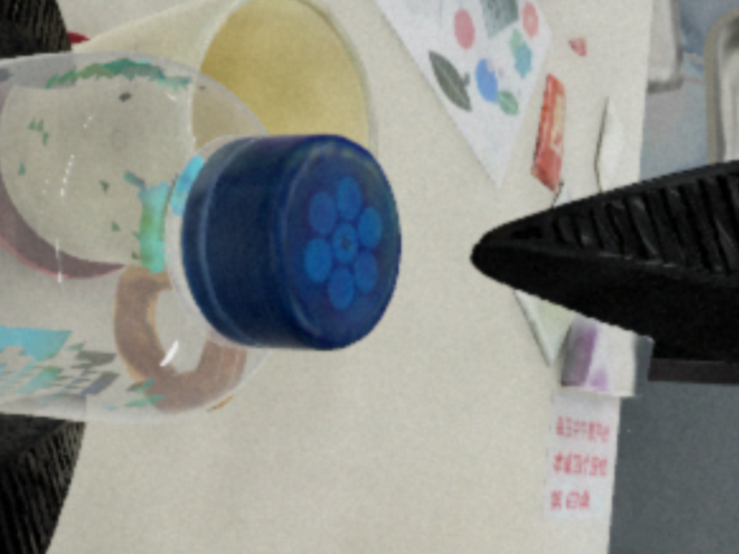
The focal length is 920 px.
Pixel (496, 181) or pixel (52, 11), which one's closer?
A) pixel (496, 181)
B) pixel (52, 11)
B
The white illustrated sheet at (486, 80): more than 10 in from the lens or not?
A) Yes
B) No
A
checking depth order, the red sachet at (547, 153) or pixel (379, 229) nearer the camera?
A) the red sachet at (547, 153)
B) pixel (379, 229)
B
